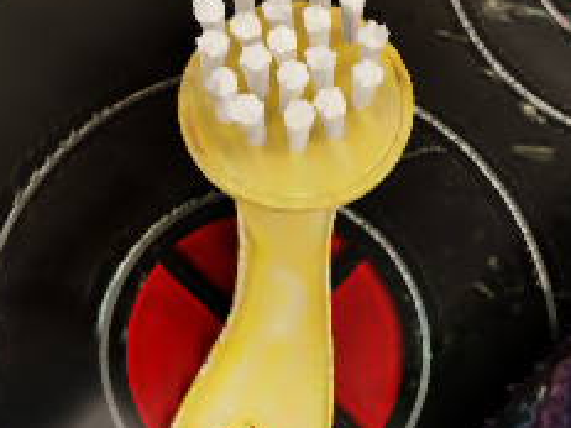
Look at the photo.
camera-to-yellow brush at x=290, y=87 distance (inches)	6.3
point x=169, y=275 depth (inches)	7.4
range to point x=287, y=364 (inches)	7.1
